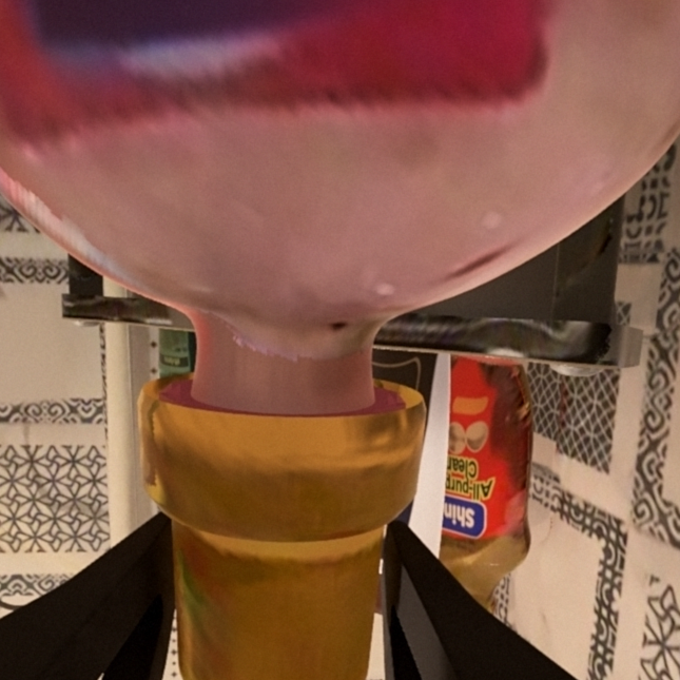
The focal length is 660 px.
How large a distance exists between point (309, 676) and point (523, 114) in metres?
0.076

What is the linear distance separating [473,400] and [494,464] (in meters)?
0.043

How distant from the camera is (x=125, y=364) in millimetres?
544

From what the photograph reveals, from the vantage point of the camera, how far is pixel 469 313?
31.5 cm

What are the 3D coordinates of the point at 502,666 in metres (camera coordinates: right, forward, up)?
(0.017, 0.067, -0.034)

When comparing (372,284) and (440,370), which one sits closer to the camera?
(372,284)

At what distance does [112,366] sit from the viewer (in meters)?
0.538

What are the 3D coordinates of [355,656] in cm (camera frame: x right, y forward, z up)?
(0.2, 9.5, -4.7)

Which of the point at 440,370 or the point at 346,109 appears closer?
the point at 346,109

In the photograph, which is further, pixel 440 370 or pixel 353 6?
pixel 440 370

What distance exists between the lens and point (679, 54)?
7.2 cm

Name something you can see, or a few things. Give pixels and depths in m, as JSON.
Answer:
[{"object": "pipe", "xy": [123, 464], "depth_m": 0.547}]

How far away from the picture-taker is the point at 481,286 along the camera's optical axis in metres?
0.315

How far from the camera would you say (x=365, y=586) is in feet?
0.310

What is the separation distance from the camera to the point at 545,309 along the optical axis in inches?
12.16

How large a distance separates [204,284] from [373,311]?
22mm

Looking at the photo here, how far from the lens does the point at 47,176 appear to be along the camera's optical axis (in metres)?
0.083

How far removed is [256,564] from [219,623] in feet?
0.037
